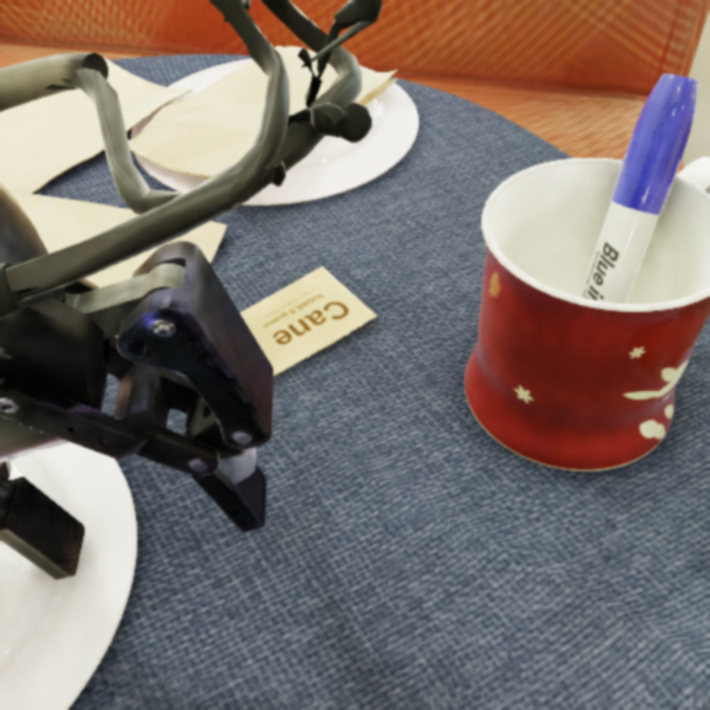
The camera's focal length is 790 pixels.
From the lens, the sugar packet at (305,332) is about 38.2 cm away.
Between the point at (523,512) and the point at (180,28), the greater distance from the camera belongs to the point at (180,28).
The image puts the marker at (613,266) at a depth of 31.2 cm.
Measured from the camera, the point at (11,147) is 50.9 cm away.
In this photo, of the point at (461,603) and the point at (383,376), the more distant one is the point at (383,376).
